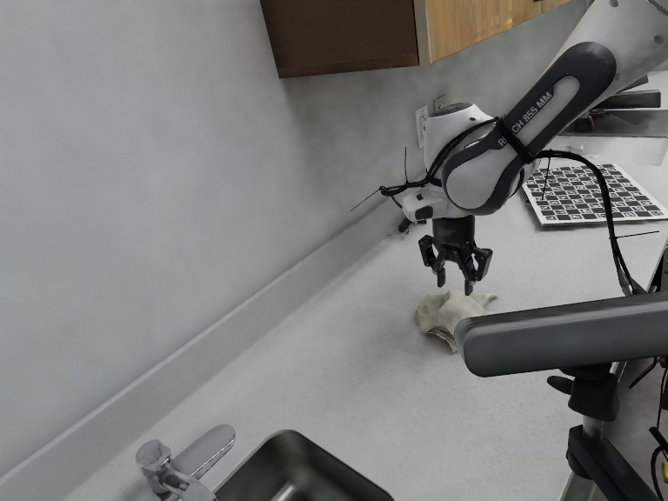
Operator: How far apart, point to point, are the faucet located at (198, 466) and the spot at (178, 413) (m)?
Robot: approx. 0.157 metres
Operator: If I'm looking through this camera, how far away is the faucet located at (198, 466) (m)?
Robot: approx. 0.694 metres
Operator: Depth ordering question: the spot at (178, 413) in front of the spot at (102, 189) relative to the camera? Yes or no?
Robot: no
